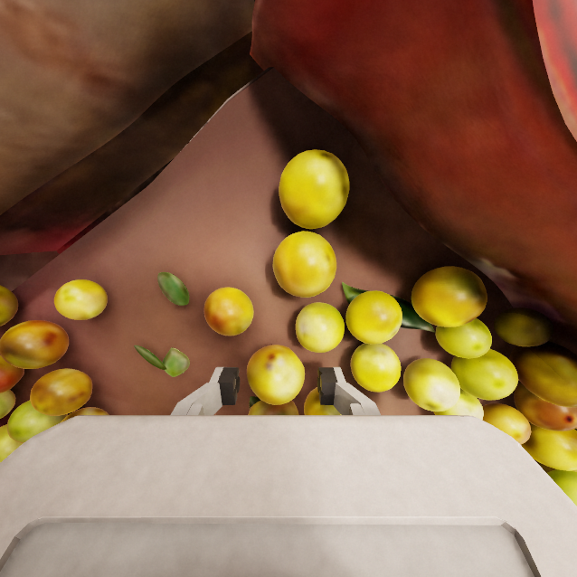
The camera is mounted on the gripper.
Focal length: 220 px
camera-nearest of the round yellow fruit near [270, 382] and the spot at pixel [451, 524]: spot at pixel [451, 524]
camera depth of the spot at pixel [391, 471] (m): 0.076
depth gap the spot at pixel [5, 335] vs the spot at pixel [209, 534] (m): 0.083
lens-to-spot at pixel [212, 444] distance (m): 0.084
